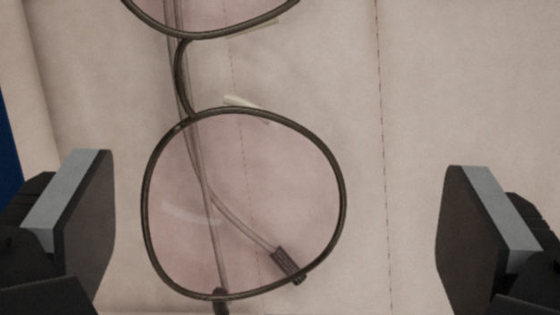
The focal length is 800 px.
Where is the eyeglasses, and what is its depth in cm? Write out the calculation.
Location: (241, 180)
Opposite edges: (147, 162), (327, 145)
Apparent size = sqrt((327 - 147)^2 + (162 - 145)^2) = 181 px
Real size: about 4.4 cm
Distance from the camera = focal length * real size / apparent size = 800 * 4.4 / 181 = 19.4 cm
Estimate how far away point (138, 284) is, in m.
0.241
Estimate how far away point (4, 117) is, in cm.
18.4
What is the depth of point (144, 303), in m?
0.243
